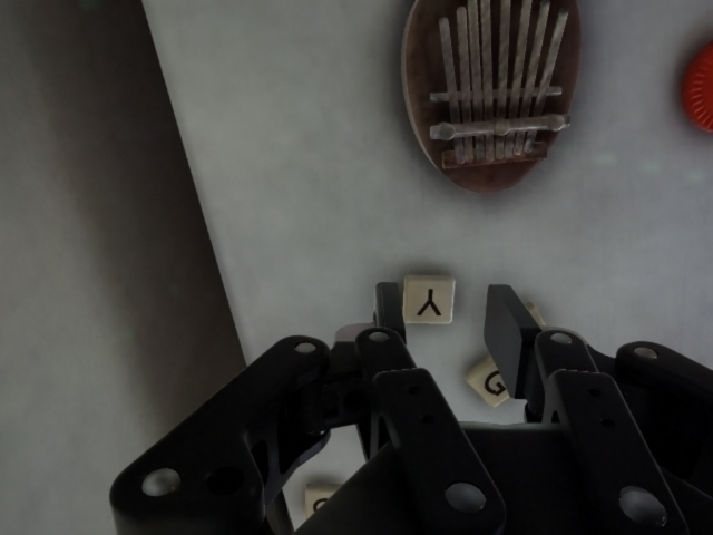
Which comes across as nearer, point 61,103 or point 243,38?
point 243,38

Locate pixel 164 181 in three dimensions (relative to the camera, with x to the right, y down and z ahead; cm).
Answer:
(-10.8, -4.8, 28.4)

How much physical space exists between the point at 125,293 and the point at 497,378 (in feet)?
0.543

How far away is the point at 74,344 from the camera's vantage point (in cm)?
18.4

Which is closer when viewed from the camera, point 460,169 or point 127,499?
point 127,499

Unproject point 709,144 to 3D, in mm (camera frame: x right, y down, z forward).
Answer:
(126, -44, 181)

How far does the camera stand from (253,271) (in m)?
0.196

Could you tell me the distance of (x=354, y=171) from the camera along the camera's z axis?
18.3 centimetres

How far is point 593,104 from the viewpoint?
176 mm

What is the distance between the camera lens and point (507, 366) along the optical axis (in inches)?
5.83

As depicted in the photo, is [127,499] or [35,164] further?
[35,164]

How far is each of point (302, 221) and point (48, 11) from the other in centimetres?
12.3

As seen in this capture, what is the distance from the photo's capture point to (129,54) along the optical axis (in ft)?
0.840

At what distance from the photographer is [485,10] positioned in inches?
5.60

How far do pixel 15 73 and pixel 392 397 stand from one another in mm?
165

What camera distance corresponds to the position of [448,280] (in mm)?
193

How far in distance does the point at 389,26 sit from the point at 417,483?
0.144 metres
